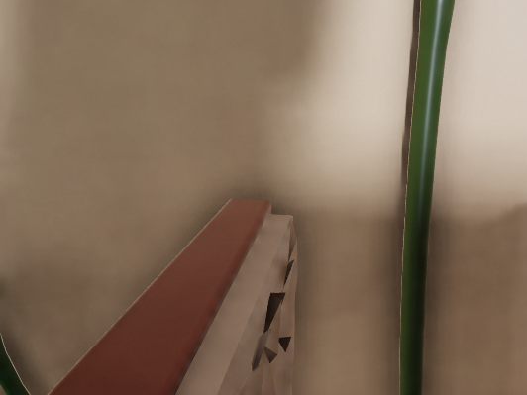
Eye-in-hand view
displacement to point (347, 105), fingertip origin, gripper axes
(in m) Round it. Answer in a sentence. I can touch point (347, 105) with my fingertips by moving 0.01m to the left, 0.02m up and 0.01m forward.
How far is point (61, 137) from the end effector fingertips? (in m) Round it. Answer in a sentence. Measured at the fingertips, my distance to point (61, 137) is 0.04m.
What's the sideways correction so the jaws line up with point (45, 109)? (in m) Round it. Answer in a sentence. Measured left/right from the fingertips, point (45, 109) sits 0.04m to the left.
